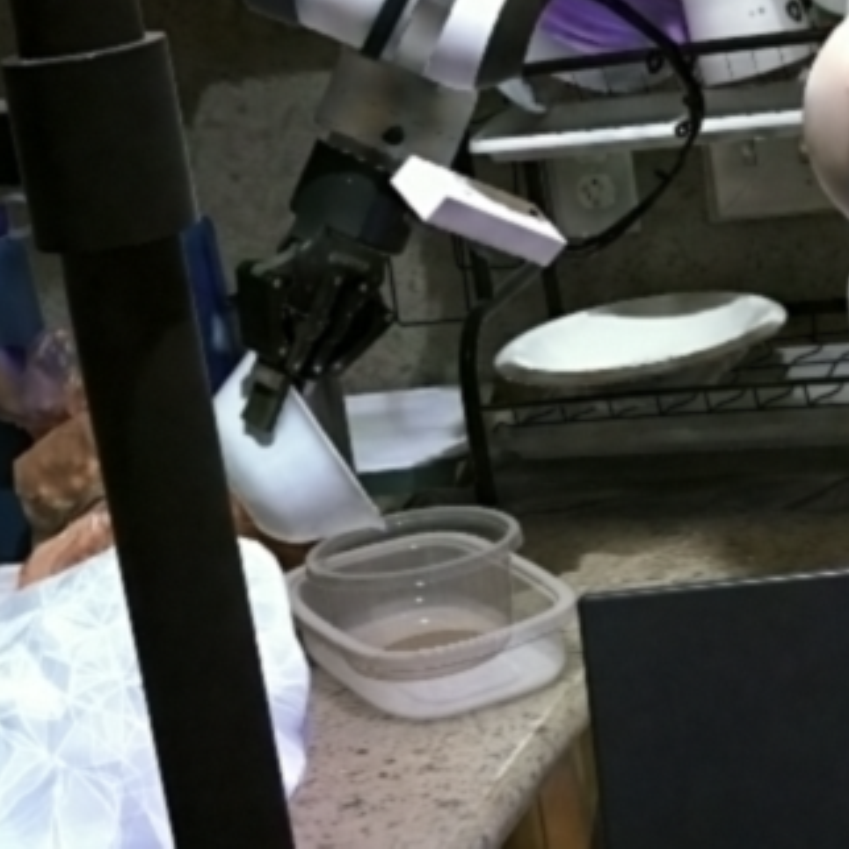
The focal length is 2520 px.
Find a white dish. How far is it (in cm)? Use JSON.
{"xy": [581, 365], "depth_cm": 201.6}
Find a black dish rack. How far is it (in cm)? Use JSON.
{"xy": [468, 359], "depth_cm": 190.2}
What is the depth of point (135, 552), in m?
0.67
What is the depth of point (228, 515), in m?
0.68
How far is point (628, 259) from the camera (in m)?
2.14
